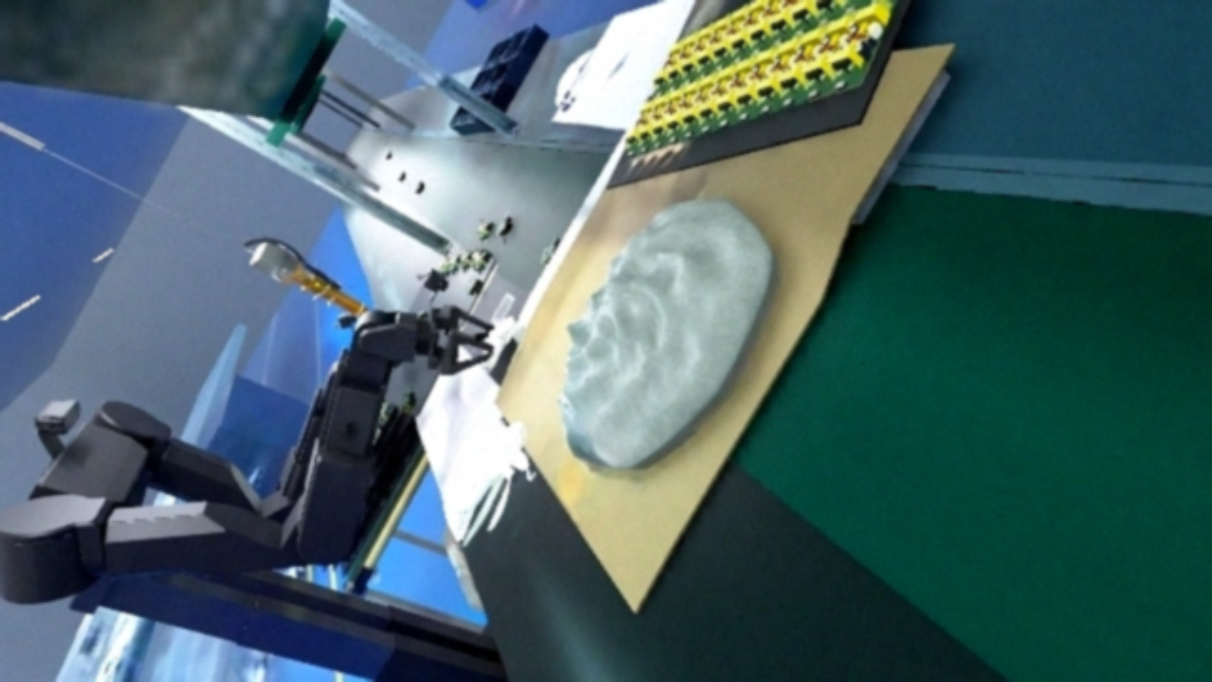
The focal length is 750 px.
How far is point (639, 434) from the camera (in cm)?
70.1
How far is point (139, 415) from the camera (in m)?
1.44
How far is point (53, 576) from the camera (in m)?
1.02
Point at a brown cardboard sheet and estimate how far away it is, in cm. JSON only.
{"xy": [800, 194], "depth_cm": 69.5}
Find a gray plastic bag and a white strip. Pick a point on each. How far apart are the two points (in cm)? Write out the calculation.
Gray plastic bag: at (686, 302), depth ~ 69.5 cm
White strip: at (540, 287), depth ~ 115.6 cm
Gap in the image plane ~ 18.0 cm
Depth gap = 115.6 - 69.5 = 46.1 cm
Total distance = sqrt(gap in the image plane**2 + depth gap**2) = sqrt(18.0**2 + 46.1**2) = 49.5 cm
